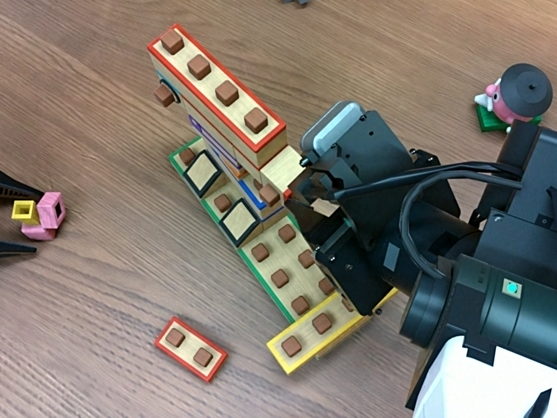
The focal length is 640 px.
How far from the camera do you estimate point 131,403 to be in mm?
590

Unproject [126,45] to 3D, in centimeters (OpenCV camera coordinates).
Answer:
(-17.4, -18.8, 73.1)

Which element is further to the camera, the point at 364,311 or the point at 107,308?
the point at 107,308

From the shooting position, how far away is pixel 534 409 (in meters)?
0.221

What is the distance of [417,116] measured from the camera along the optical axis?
680 mm

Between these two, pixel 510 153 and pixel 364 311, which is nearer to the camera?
pixel 510 153

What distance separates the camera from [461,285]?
0.877 feet

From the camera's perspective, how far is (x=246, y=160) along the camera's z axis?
0.502 m

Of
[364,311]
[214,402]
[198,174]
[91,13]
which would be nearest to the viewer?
[364,311]

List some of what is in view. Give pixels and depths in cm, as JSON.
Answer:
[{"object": "block", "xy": [213, 177], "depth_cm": 61.6}, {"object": "pink yellow toy", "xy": [44, 219], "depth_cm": 61.8}, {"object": "long red-edged brick", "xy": [183, 66], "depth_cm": 49.0}, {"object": "small red-edged plate", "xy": [185, 349], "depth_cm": 58.9}, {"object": "yellow-edged brick", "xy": [321, 322], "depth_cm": 53.2}]

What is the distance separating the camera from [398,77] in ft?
2.290

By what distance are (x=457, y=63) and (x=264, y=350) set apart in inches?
14.70

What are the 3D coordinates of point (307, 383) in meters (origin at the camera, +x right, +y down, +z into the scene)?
(0.026, 0.161, 0.589)

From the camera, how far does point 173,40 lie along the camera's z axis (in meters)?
0.485

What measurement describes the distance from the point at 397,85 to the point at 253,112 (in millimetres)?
284

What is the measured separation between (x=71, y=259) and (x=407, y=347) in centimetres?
34.1

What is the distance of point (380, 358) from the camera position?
594mm

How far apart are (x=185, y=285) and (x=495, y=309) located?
40.8 cm
